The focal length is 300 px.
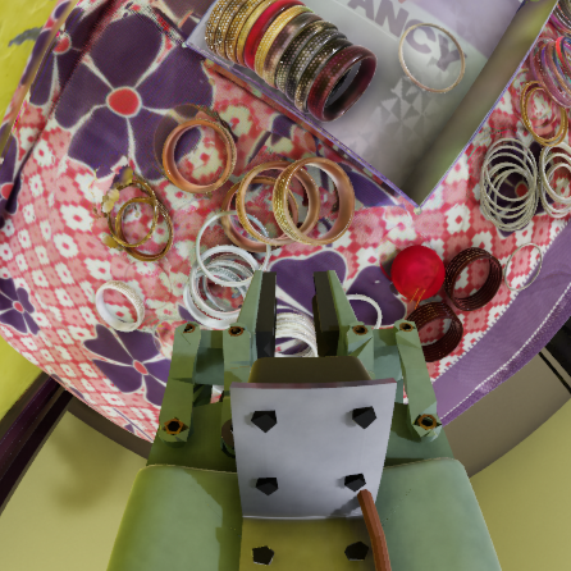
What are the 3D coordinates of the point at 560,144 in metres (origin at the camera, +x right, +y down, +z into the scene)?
(0.294, -0.133, 0.201)

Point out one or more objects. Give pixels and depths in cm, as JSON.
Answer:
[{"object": "open rectangular box", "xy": [418, 144], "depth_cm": 22.7}, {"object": "dark dotted bangle", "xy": [292, 48], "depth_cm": 14.8}, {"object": "single copper bangle", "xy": [169, 155], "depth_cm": 23.6}]

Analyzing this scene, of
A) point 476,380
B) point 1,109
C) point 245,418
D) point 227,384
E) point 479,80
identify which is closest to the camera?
point 245,418

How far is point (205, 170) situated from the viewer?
252 mm

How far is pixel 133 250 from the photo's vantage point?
288 mm

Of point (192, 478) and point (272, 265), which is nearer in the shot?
point (192, 478)

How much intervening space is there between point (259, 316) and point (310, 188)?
14.9 centimetres

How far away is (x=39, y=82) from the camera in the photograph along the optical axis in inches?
7.67

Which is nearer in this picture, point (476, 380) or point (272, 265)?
point (272, 265)

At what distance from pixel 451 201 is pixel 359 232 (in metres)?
0.098

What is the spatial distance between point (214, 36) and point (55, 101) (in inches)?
8.22

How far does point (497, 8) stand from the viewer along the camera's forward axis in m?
0.149

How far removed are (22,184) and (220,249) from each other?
0.927 feet

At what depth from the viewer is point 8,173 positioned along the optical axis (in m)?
0.245

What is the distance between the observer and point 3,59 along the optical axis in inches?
6.05

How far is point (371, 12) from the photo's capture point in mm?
172

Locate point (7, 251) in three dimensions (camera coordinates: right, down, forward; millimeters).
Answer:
(-401, -28, 306)

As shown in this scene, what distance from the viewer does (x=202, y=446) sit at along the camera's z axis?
7.9 cm
